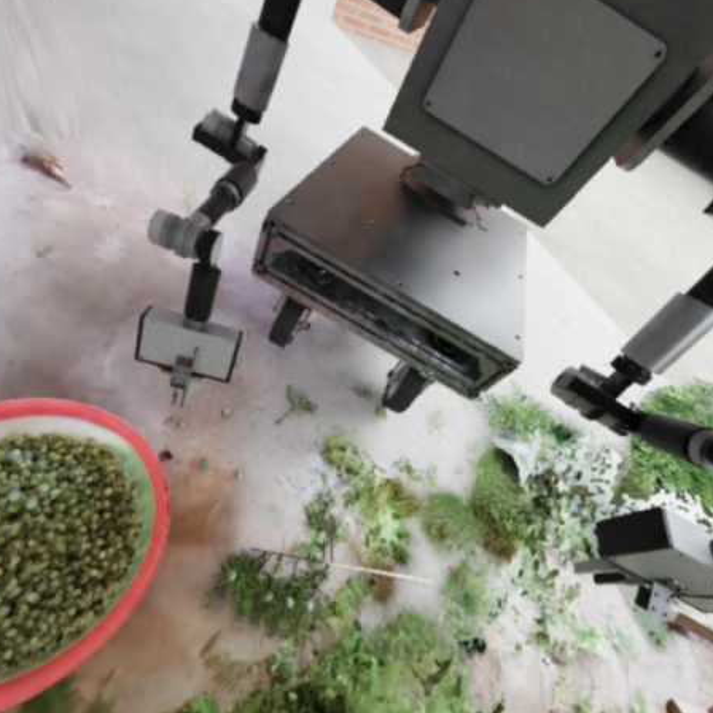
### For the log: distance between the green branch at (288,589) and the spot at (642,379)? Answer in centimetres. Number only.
67.4

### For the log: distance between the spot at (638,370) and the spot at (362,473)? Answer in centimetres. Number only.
53.3

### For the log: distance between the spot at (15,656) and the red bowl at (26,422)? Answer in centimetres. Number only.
30.2

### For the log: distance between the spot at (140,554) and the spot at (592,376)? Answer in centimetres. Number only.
77.5

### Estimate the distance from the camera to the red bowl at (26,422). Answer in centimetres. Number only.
55.0

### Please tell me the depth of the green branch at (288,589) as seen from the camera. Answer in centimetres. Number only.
63.6

